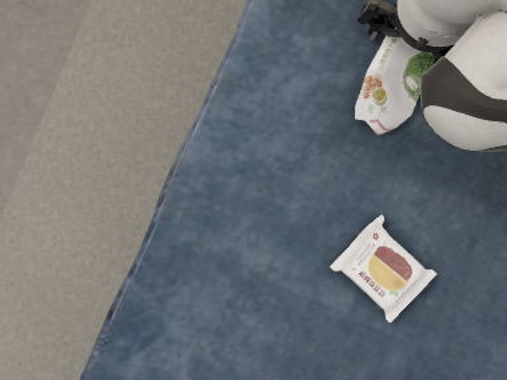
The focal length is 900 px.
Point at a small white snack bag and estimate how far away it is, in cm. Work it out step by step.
Location: (382, 254)
Edge pixels: (355, 240), (416, 297)
Size in the image = sqrt((416 - 355)^2 + (297 - 240)^2) = 83 px
Physical size ≈ 9.9 cm
Depth = focal length * physical size / size in the image = 900 * 9.9 / 83 = 107.3 cm
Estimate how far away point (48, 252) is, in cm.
185.9
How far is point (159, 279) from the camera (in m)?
1.10
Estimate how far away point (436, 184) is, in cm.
111.2
